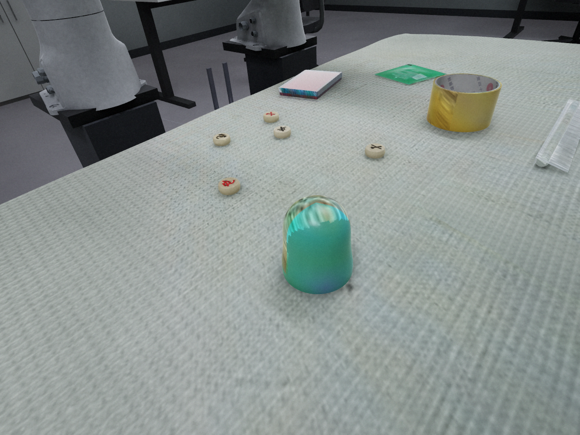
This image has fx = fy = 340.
3D distance between point (346, 282) and the clear plastic strip near (567, 141):
363 mm
d_depth(the green sachet packet near (406, 74), the turquoise brown dome near (304, 229)):
433 mm
estimated depth of the yellow tape roll near (476, 107):
457 mm
the clear plastic strip near (567, 141) observed depth:
427 mm
point (329, 231) range from camera:
246 mm
point (107, 95) z-depth:
604 mm
